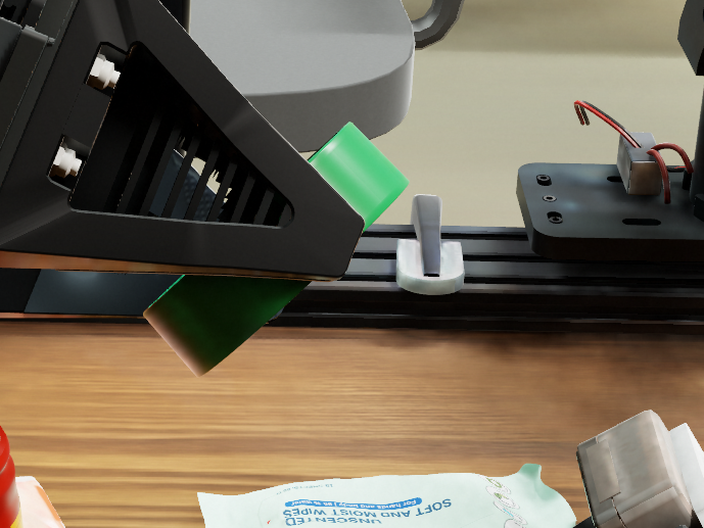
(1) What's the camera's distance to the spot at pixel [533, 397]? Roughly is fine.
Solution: 88 cm
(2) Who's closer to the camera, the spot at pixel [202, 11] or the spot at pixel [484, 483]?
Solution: the spot at pixel [484, 483]
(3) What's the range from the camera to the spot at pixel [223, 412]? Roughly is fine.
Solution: 86 cm
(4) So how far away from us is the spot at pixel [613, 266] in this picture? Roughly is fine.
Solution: 94 cm
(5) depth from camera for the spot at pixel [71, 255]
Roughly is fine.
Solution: 47 cm
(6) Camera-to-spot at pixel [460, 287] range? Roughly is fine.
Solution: 92 cm
